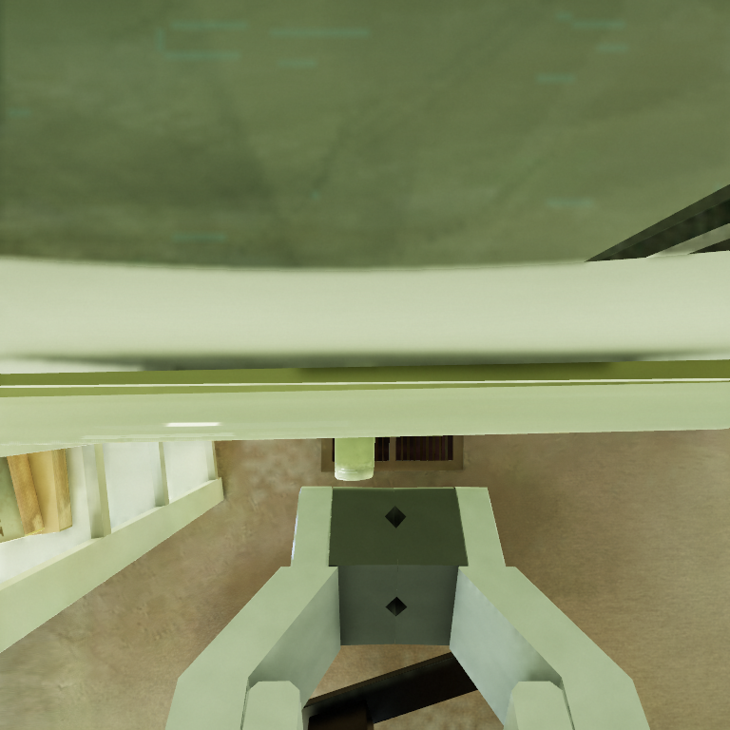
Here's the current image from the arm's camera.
1. How big is the depth gap between the point at (100,604) and the thick book at (45,467)? A rough figure will do.
By about 0.62 meters.
2. Compared to the point at (68,157), how much farther from the lens is the point at (660,656)? A rough figure will do.
The point at (660,656) sits 0.97 meters further back.
3. How far is the thick book at (45,467) from the point at (67,430)? A rough figure will do.
It comes to 0.69 meters.
